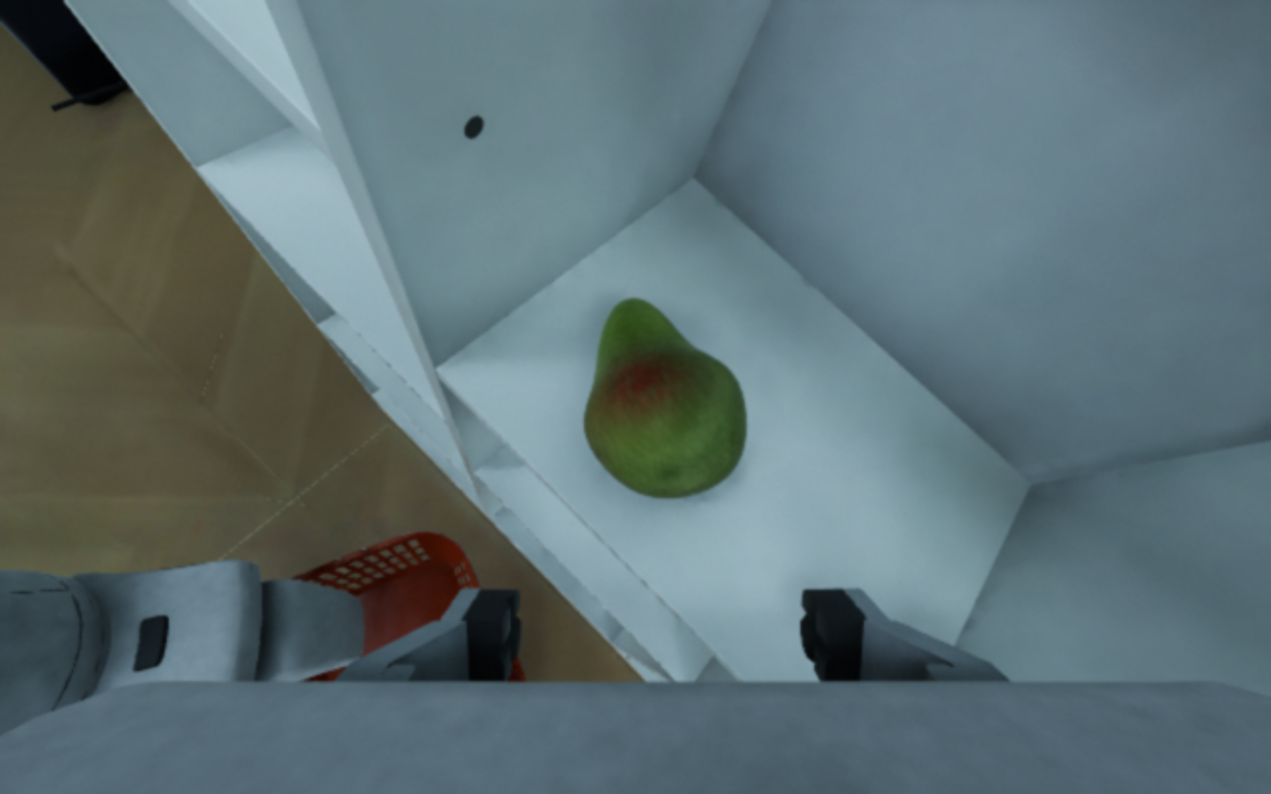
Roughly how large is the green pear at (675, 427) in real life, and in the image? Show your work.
Actual size ≈ 7.0 cm
Opposite edges: (595, 360), (730, 472)
Size in pixels = √((730 - 595)² + (472 - 360)²) = 175 px
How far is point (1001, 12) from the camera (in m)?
0.18
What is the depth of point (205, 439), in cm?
79.6
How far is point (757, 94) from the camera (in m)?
0.26
